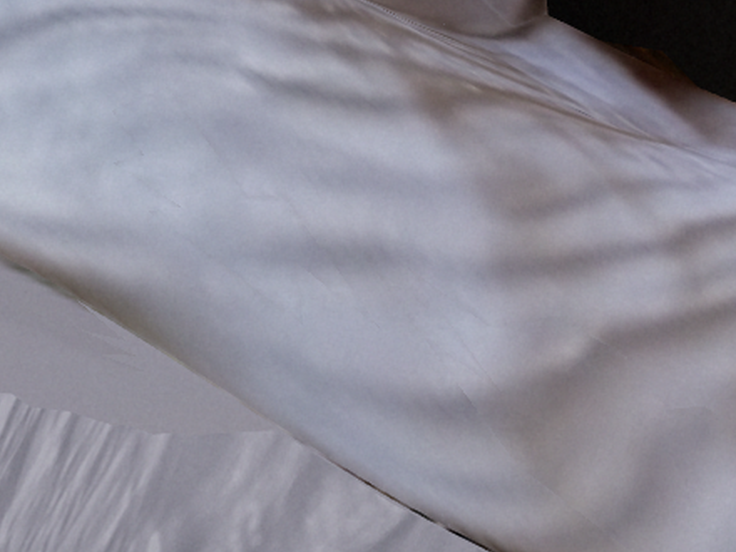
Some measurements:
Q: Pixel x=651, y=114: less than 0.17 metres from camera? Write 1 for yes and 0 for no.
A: 0
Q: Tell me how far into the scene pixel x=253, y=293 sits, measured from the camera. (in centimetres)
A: 26.7 centimetres
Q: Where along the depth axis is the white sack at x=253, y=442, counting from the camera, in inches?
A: 15.6 inches
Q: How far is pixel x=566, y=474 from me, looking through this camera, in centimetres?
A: 29.6 centimetres
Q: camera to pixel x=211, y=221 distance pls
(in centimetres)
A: 26.5 centimetres
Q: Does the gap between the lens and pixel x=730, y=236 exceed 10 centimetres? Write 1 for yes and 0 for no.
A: 1
